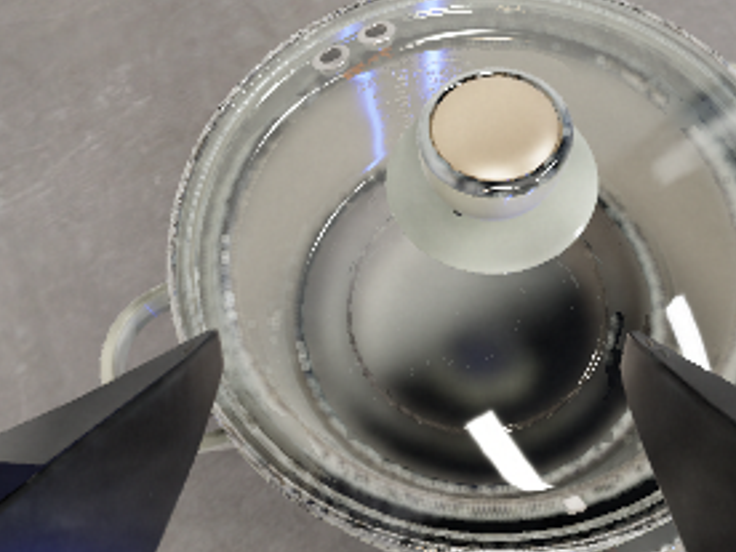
I'd like the distance from the camera to pixel (294,486). Reply in plain English. Answer: Pixel (294,486) sits 18.7 centimeters from the camera.
I'd like the distance from the camera to pixel (513,84). Reply in plain English. Answer: Pixel (513,84) sits 17.5 centimeters from the camera.
I'd like the distance from the camera to pixel (116,244). Reply in plain English. Answer: Pixel (116,244) sits 40.3 centimeters from the camera.
I'd like the distance from the camera to pixel (716,470). Reply in plain English. Answer: Pixel (716,470) sits 9.2 centimeters from the camera.
